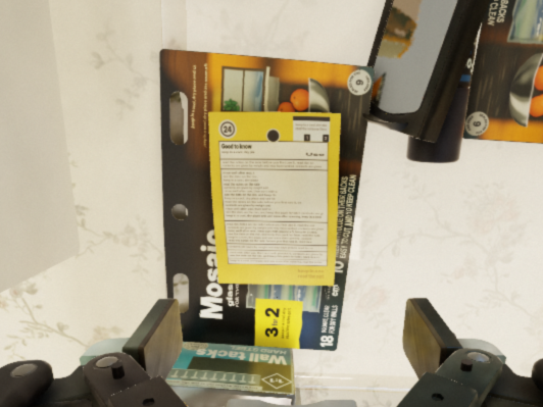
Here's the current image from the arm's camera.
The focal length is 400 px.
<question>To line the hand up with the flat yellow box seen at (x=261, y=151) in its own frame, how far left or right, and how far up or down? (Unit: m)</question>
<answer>You'd move 0.019 meters to the left and 0.053 meters up.</answer>
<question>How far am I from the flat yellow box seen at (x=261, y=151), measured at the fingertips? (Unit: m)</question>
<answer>Roughly 0.115 meters.</answer>
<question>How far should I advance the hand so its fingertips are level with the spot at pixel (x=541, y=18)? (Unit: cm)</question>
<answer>11.9 centimeters along the approach axis.</answer>
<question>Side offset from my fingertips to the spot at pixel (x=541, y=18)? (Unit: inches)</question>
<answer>Roughly 5.7 inches to the right.</answer>
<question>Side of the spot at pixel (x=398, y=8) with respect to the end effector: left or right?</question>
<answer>Right!</answer>
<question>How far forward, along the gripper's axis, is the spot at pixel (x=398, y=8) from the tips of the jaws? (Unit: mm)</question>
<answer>That'd be 121 millimeters.</answer>
